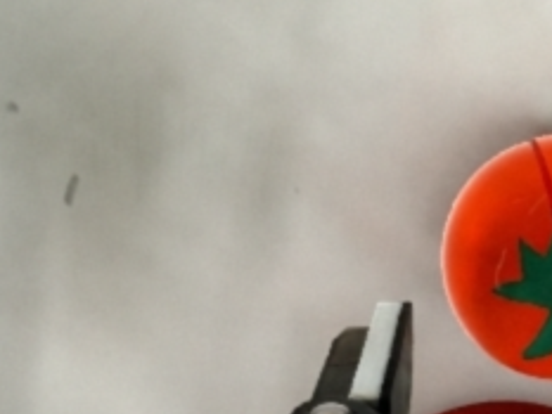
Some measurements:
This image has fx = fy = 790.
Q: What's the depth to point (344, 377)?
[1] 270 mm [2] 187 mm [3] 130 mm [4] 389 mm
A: 3
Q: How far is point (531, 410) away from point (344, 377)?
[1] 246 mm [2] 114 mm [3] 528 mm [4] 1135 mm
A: 2
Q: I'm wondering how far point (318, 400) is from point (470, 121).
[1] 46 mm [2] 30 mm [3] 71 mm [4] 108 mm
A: 4
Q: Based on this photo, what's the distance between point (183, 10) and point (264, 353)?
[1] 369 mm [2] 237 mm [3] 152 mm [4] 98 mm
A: 4
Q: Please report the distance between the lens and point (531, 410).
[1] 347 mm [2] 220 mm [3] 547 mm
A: 2
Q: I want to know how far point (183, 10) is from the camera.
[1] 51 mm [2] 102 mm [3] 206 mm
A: 3
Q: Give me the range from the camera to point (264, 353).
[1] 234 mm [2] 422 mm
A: 1
